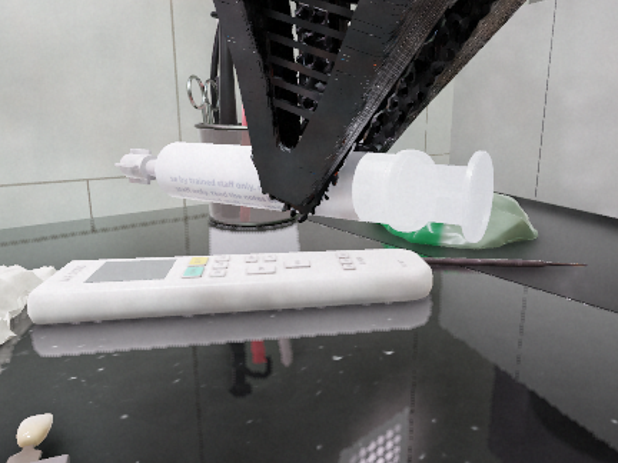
How far away does the white syringe located at (x=399, y=205) sit from the point where this was shot? Tell me briefly. 10.6 centimeters or so.
Need to know how much deeper the pointed probe located at (x=437, y=260) is than the spot at pixel (x=193, y=459). Tell me briefly. Just about 14.3 centimeters.
Quick one: depth of the white remote control located at (x=189, y=286)? Tell me briefly. 21.1 centimeters.
What's the straight distance from the white remote control located at (x=189, y=286) over to the white syringe located at (x=399, y=205)? Tell me briefly. Best guess: 13.0 centimeters.
Would you say the spot at pixel (x=199, y=310) or the spot at pixel (x=417, y=127) is farther from the camera? Answer in a sentence. That's the spot at pixel (x=417, y=127).
